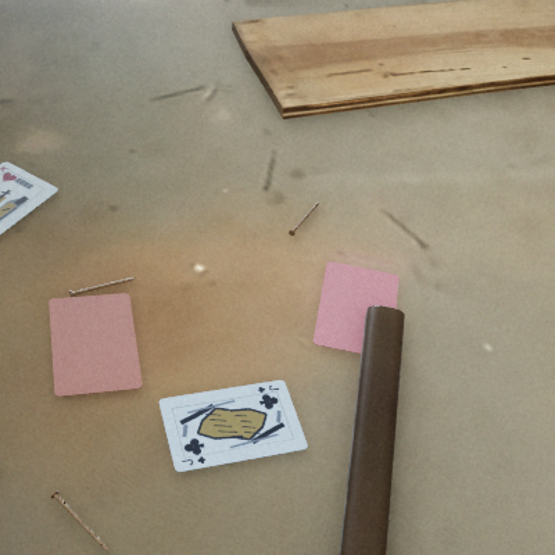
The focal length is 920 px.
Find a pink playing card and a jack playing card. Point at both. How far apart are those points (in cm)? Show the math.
Pink playing card: pixel (88, 339), depth ≈ 63.2 cm
Jack playing card: pixel (207, 422), depth ≈ 59.4 cm
Gap across the image ≈ 9.9 cm
Depth gap = 63.2 - 59.4 = 3.8 cm
Total distance = √(gap across the image² + depth gap²) = √(9.9² + 3.8²) = 10.6 cm
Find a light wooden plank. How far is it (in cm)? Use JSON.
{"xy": [451, 65], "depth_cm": 91.9}
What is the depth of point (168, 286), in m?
0.678
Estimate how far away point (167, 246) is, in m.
0.708
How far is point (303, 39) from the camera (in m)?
0.922
